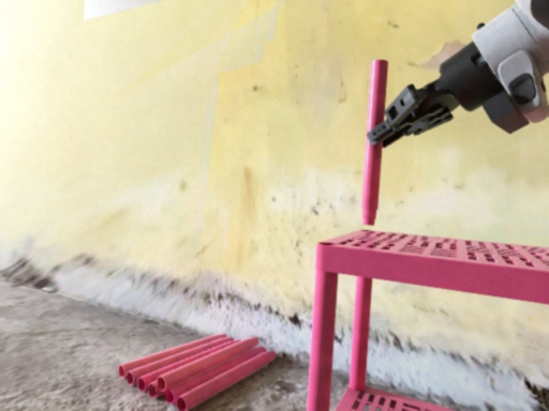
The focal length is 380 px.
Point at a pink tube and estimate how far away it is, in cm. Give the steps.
Location: (371, 213)
Edge pixels: (368, 224), (374, 145)
Span in pixels = √((374 − 368)² + (224 − 145)²) = 79 px
True span ≈ 11.8 cm
Distance from the camera = focal length × true span ÷ span in pixels = 380 × 11.8 ÷ 79 = 56.8 cm
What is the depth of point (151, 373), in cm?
66.8
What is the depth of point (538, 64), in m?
0.42
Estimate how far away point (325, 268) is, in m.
0.40
